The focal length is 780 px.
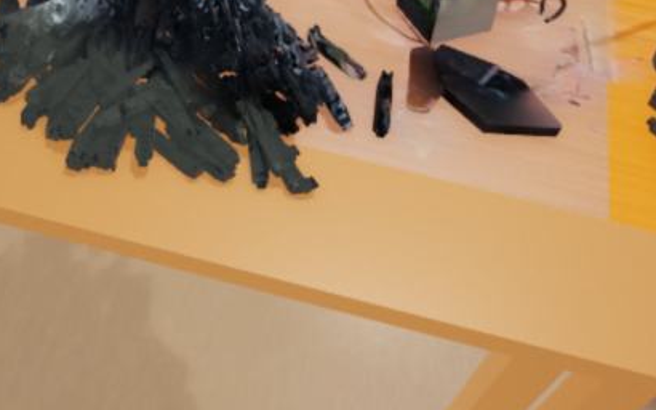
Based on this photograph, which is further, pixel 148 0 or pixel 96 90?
pixel 148 0

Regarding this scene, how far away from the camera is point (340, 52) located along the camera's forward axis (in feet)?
2.616

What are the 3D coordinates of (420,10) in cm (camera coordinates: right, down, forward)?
(9.3, -20.0, 84.1)

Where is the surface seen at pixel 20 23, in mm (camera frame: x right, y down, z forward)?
(-289, -171, 723)

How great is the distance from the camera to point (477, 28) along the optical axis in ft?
2.821

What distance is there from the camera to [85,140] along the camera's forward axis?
669mm

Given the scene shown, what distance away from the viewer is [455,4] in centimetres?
81.8

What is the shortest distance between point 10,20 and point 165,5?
148 mm

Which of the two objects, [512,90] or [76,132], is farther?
[512,90]

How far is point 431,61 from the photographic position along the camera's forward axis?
0.815m

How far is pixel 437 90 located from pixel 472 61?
0.165 feet

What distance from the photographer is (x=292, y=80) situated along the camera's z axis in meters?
0.743

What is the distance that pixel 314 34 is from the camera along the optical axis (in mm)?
808

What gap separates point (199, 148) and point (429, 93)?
0.244 meters

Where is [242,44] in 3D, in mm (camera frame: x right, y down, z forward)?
(-83, -153, 752)

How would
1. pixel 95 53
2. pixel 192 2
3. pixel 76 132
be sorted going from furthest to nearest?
1. pixel 192 2
2. pixel 95 53
3. pixel 76 132

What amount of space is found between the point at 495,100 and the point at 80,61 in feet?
1.299

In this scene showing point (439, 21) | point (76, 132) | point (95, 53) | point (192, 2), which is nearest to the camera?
point (76, 132)

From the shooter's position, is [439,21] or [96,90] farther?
[439,21]

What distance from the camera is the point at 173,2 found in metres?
0.757

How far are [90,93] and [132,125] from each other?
0.062 metres

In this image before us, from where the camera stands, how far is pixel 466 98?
2.559 ft

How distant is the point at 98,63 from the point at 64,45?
0.040m
